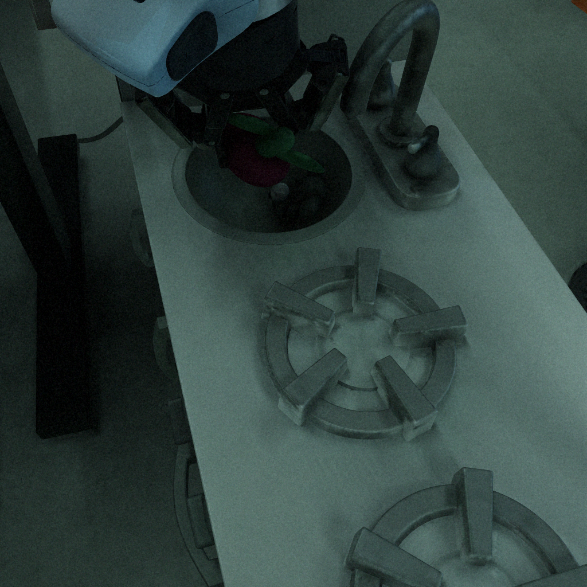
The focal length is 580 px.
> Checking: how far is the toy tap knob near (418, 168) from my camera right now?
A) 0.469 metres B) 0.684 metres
A
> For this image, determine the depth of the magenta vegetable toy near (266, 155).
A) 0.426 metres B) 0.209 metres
A
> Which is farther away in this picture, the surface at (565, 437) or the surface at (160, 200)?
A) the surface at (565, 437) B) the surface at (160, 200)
B
